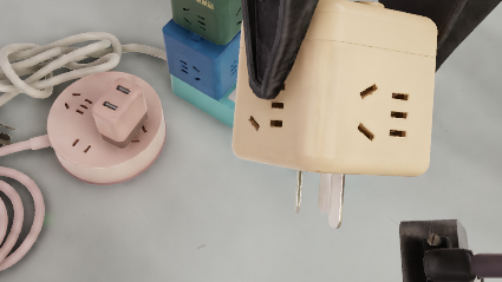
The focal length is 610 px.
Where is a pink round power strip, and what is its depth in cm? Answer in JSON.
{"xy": [92, 151], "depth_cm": 51.5}
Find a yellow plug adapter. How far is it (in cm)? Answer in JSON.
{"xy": [376, 74], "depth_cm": 20.6}
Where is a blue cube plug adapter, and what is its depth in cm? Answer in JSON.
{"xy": [191, 50], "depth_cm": 50.4}
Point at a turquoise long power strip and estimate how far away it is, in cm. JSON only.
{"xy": [227, 104], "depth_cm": 53.8}
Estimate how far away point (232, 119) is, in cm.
54.7
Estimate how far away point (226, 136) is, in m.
0.555
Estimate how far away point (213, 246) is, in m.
0.494
